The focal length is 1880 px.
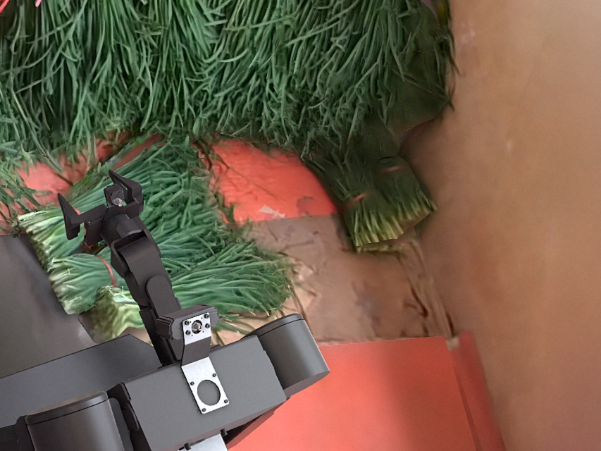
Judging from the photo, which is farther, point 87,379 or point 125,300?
point 125,300

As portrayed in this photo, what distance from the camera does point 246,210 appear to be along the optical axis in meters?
3.87

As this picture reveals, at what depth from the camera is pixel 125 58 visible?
3.64 metres

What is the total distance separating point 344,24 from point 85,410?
1.42 m

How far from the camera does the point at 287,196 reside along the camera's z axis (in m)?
3.94

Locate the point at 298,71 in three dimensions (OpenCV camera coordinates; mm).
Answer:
(-4, -311, 3812)

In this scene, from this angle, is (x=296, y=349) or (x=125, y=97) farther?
(x=125, y=97)

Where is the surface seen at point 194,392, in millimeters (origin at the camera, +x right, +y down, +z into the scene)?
(-154, 244, 2752)

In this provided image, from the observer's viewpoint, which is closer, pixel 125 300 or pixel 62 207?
pixel 62 207

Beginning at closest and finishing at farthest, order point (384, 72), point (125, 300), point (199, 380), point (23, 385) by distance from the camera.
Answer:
point (199, 380), point (23, 385), point (125, 300), point (384, 72)

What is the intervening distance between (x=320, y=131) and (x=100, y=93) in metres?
0.49

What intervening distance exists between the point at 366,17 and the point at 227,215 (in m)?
0.49

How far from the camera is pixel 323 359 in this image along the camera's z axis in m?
2.92

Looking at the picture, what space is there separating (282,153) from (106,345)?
85.0cm

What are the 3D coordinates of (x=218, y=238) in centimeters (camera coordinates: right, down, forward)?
(-16.4, 2.6, 377.5)

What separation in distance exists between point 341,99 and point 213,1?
0.33 metres

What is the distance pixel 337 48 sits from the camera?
12.581 ft

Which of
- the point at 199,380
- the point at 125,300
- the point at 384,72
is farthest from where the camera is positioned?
the point at 384,72

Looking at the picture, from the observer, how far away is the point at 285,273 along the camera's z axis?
149.64 inches

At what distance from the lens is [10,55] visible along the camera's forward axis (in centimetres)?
359.2

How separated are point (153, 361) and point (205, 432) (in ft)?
1.94

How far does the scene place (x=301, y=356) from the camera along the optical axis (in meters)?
2.89

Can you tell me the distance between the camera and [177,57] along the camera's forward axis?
144.48 inches
